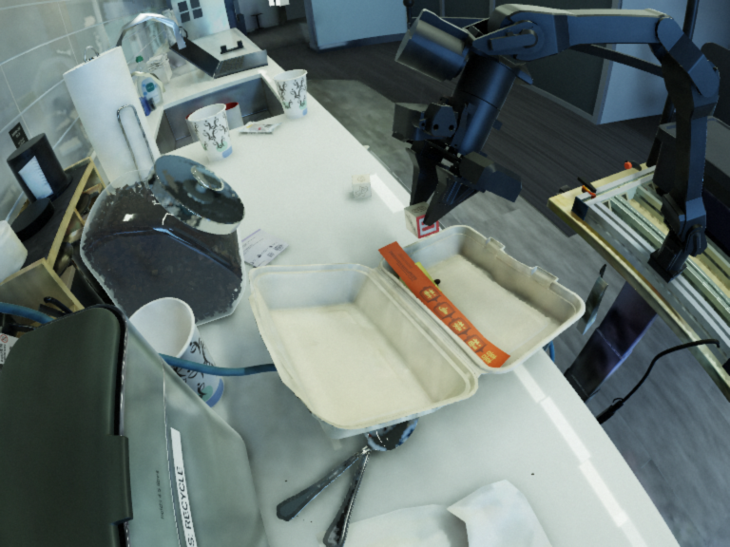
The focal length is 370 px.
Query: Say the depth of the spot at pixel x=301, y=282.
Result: 42.9 cm
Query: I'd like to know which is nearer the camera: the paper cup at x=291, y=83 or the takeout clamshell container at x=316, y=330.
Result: The takeout clamshell container
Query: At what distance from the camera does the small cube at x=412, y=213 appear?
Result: 42.7 cm
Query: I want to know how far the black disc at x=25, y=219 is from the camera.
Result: 31.9 cm
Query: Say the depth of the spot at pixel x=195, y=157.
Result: 81.1 cm
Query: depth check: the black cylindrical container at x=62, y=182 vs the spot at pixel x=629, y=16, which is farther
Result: The black cylindrical container at x=62, y=182
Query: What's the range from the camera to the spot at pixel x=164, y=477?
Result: 16.5 cm
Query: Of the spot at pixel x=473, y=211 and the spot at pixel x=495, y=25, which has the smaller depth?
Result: The spot at pixel x=495, y=25
